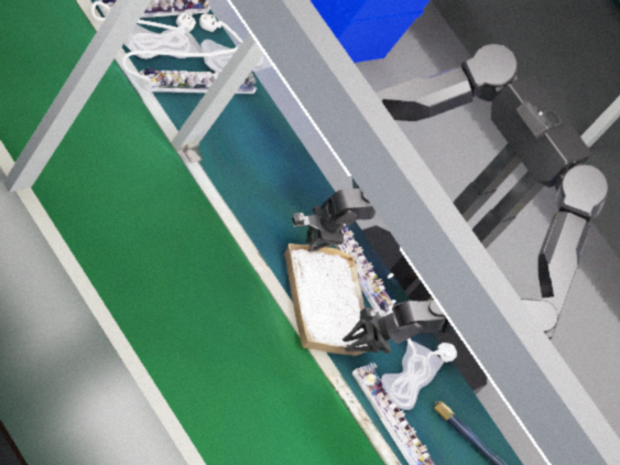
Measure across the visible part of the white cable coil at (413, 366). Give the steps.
Physical span ~ 9.2 cm
Edges: (403, 357), (430, 381)
Span in pixels = sqrt((430 - 403)**2 + (381 - 357)**2) = 36 px
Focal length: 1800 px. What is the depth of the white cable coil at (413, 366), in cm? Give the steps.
Distance = focal length * physical span / span in pixels = 1800 * 9.2 / 36 = 460.0 cm
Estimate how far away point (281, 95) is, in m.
6.06
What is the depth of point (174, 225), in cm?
440.9
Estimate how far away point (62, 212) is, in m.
4.24
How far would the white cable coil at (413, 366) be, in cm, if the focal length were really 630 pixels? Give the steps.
Distance = focal length * physical span / span in pixels = 630 * 9.2 / 36 = 161.0 cm
